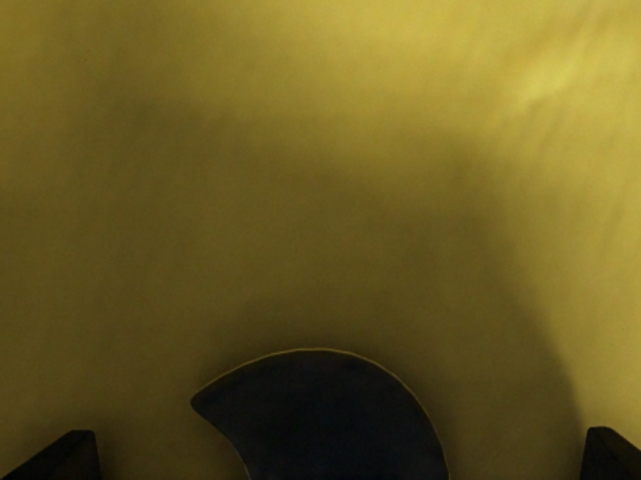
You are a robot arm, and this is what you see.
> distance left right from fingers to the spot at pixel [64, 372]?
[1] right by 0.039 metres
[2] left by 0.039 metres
2
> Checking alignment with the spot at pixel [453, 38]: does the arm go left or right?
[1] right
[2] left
1
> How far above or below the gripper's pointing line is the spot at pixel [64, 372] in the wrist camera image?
up by 0.010 metres
